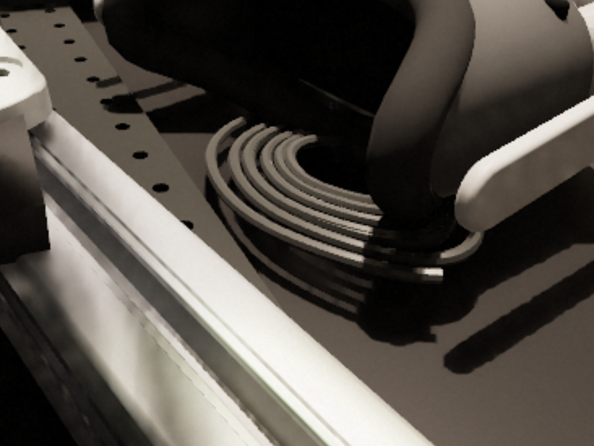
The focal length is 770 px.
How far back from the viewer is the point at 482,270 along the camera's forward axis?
0.861 feet

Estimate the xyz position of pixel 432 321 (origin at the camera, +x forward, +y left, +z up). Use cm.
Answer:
(23.9, -4.0, -2.9)

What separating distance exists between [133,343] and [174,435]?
0.024m

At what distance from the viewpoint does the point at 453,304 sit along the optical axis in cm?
24.7

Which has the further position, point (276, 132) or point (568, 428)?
point (276, 132)

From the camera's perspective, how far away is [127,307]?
0.526 feet

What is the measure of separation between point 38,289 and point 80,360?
21 millimetres

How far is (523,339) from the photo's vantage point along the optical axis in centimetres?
23.6

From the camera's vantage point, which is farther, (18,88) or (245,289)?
(18,88)

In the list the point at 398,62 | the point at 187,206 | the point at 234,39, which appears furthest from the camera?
the point at 234,39

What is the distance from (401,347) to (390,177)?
0.051 meters

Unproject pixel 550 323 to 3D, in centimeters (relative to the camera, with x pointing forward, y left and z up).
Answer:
(24.3, -7.6, -3.0)

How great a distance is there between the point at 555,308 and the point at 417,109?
85 millimetres

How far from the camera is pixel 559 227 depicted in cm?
28.6

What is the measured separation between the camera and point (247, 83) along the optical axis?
12.72 inches

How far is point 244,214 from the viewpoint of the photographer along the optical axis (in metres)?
0.253

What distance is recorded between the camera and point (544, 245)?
27.6cm
